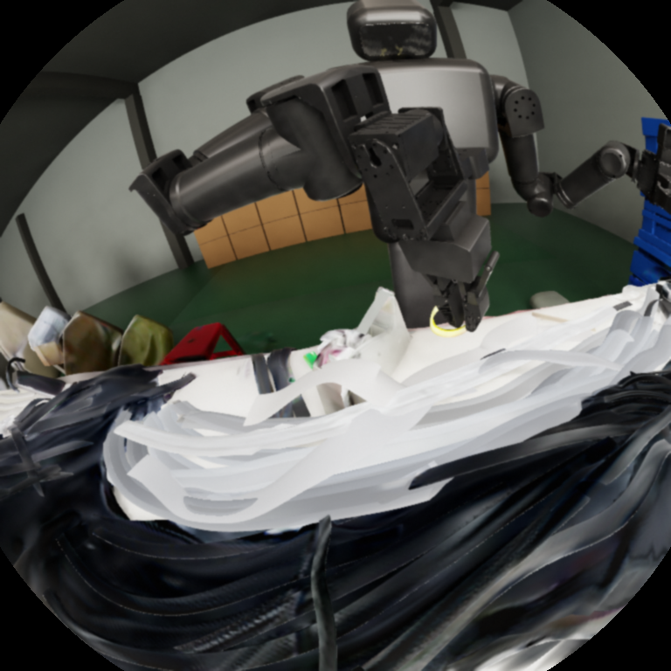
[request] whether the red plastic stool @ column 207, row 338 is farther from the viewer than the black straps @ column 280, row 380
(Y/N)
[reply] Y
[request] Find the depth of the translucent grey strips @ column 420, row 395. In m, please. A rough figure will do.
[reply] 0.29
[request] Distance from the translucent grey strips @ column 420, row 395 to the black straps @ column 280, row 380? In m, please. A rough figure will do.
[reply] 0.24
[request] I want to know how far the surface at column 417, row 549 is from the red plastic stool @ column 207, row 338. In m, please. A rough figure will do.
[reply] 1.37
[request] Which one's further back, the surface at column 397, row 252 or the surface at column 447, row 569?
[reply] surface at column 397, row 252
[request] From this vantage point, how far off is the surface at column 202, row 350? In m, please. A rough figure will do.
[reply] 1.22
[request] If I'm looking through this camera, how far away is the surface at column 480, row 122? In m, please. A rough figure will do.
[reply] 0.33
